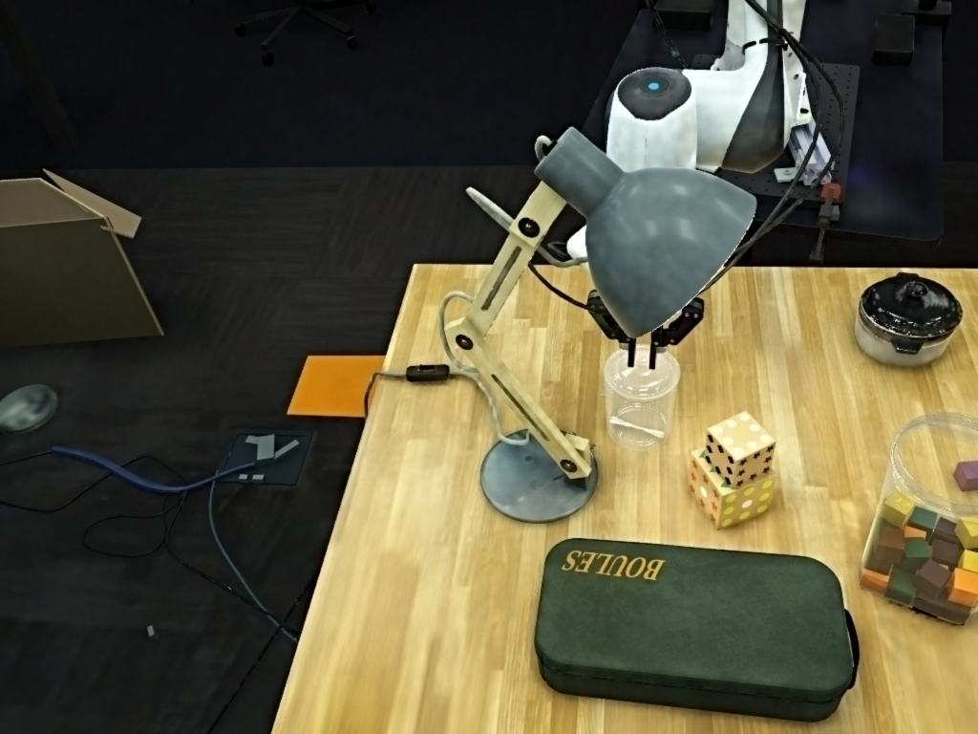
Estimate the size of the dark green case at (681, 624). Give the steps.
True size ≈ 31.2 cm
Endpoints: (537, 608), (858, 645)
Size in pixels = √((858 − 537)² + (645 − 608)²) = 323 px
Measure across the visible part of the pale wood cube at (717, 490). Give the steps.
True size ≈ 9.9 cm
Endpoints: (687, 481), (769, 507)
Size in pixels = √((769 − 687)² + (507 − 481)²) = 86 px
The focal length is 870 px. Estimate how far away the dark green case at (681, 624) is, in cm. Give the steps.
Distance from the camera = focal length × true size ÷ size in pixels = 870 × 31.2 ÷ 323 = 84.0 cm
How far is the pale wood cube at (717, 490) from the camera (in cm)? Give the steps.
Distance from the camera = focal length × true size ÷ size in pixels = 870 × 9.9 ÷ 86 = 100.2 cm
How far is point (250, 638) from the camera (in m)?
1.816
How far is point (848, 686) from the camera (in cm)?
83.0
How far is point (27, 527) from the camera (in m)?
2.082
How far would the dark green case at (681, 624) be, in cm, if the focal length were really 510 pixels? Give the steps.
Distance from the camera = focal length × true size ÷ size in pixels = 510 × 31.2 ÷ 323 = 49.3 cm
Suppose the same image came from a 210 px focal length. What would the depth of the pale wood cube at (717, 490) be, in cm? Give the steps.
Distance from the camera = focal length × true size ÷ size in pixels = 210 × 9.9 ÷ 86 = 24.2 cm
